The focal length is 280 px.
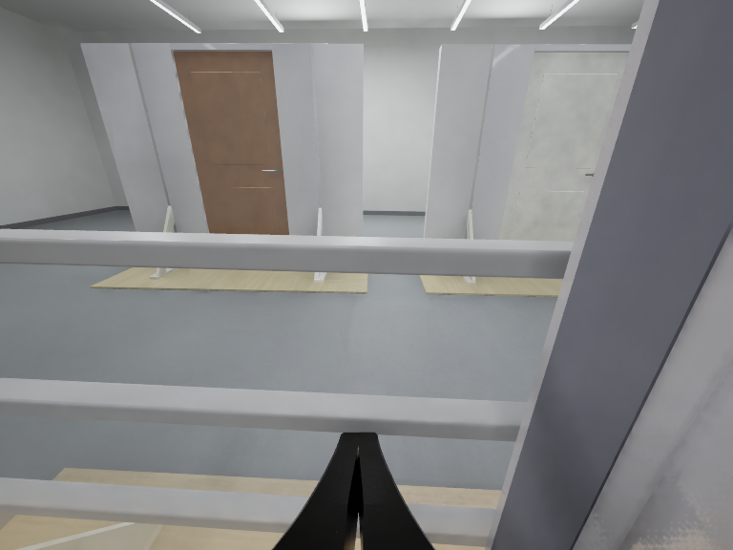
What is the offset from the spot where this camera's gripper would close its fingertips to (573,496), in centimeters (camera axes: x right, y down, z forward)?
(4.3, -2.5, -5.3)

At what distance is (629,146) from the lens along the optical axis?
45mm

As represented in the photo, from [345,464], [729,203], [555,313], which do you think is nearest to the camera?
[729,203]

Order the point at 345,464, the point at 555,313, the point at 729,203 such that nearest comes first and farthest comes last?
the point at 729,203, the point at 555,313, the point at 345,464

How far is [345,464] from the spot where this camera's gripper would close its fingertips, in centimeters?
2.5

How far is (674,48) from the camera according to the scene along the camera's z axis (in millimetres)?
39

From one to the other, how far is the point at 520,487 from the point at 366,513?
0.136 feet

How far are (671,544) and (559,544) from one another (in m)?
0.022

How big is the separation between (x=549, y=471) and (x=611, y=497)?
0.017 m

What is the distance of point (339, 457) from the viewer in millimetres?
90

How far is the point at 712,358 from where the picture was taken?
1.33 inches

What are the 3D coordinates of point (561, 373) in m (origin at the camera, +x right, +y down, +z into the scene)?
(0.041, 0.021, 0.060)

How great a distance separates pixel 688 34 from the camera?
37mm

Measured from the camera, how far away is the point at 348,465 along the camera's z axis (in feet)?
0.283

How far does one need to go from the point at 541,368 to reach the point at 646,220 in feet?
0.133

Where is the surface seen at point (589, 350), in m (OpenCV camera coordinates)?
(0.041, 0.014, 0.053)

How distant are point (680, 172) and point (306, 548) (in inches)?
3.60

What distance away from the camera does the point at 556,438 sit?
0.201 feet

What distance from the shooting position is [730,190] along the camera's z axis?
32mm

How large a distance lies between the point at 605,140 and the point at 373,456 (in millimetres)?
100

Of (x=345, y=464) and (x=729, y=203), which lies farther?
(x=345, y=464)

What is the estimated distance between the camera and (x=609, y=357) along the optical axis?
4.8 centimetres

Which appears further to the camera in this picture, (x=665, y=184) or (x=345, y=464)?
(x=345, y=464)

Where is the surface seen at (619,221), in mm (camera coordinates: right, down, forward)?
(42, -9, 47)
